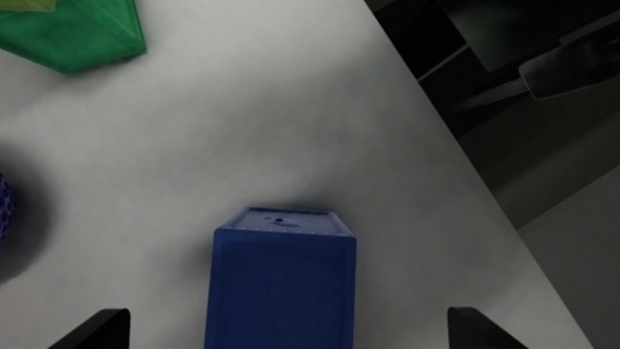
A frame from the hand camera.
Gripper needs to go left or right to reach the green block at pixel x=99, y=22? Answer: Relative to the gripper, the green block at pixel x=99, y=22 is on the left.
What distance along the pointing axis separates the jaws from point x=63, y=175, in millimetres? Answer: Point x=63, y=175 lies ahead of the gripper tips, along the gripper axis, by 64 mm.
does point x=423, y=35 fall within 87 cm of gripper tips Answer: yes
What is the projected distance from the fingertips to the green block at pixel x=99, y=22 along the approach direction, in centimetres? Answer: Along the tool axis, the green block at pixel x=99, y=22 sits beyond the tool tip by 3.3 cm.
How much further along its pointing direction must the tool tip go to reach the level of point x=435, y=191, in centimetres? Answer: Along the gripper's pointing direction, point x=435, y=191 lies ahead of the fingertips by 6.4 cm.
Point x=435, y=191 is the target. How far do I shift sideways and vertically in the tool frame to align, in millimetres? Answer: In the gripper's frame, pointing the fingers straight at point x=435, y=191 calls for a shift of 86 mm to the right and 33 mm up.
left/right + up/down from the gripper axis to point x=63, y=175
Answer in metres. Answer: The sideways and vertical offset from the gripper's axis to point x=63, y=175 is 0.139 m to the left and 0.042 m up.
